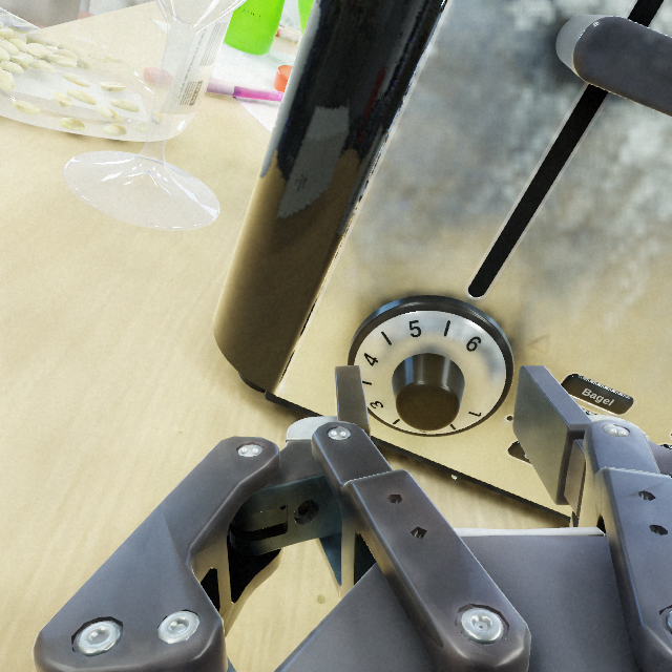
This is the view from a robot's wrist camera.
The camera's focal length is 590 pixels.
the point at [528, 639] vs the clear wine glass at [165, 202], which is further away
My answer is the clear wine glass at [165, 202].

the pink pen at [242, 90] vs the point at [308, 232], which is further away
My answer is the pink pen at [242, 90].

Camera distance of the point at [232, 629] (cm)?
15.2 cm, roughly.

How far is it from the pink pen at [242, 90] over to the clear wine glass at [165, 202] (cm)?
23.9 cm

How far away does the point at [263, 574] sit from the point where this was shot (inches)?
I'd estimate 4.7 in.

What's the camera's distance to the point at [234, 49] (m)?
Somewhere near 0.630 m.

